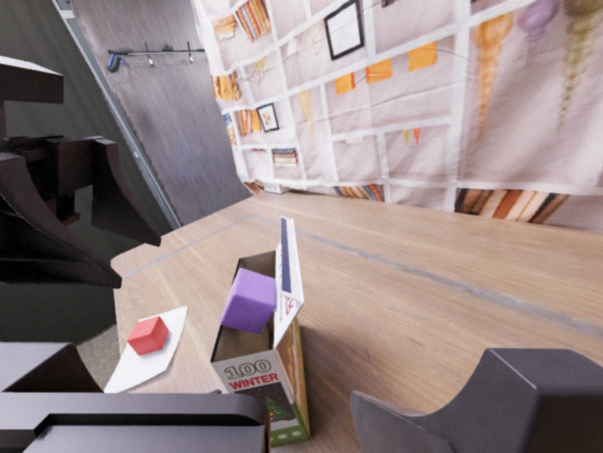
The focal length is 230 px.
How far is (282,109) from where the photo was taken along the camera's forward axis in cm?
85.3

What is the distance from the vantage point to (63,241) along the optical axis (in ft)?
0.582

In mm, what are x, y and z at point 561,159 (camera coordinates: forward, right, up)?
(433, 476, 123)

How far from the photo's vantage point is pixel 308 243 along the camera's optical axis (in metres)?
0.615

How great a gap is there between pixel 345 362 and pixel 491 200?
19.72 inches

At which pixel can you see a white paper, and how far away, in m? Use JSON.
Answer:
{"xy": [135, 371], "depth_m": 0.371}

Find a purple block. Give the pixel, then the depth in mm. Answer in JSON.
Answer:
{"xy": [243, 297], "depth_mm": 207}

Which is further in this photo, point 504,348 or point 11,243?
point 11,243

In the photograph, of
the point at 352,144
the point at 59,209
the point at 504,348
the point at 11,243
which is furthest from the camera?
the point at 352,144

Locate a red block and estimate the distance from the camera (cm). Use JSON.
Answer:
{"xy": [144, 332], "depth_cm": 38.4}

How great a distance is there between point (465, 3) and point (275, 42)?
0.535m

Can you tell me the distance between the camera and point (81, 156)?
0.222 m

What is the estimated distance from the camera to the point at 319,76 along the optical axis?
0.686m

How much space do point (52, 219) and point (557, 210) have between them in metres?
0.739

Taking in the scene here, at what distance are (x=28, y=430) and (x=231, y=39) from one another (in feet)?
3.723

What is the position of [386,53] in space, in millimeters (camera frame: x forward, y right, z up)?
(546, 198, 403)

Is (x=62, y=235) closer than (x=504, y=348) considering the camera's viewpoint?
No

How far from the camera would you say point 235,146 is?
3.622ft

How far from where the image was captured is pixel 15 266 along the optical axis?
0.607 ft

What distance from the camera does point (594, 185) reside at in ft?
1.335
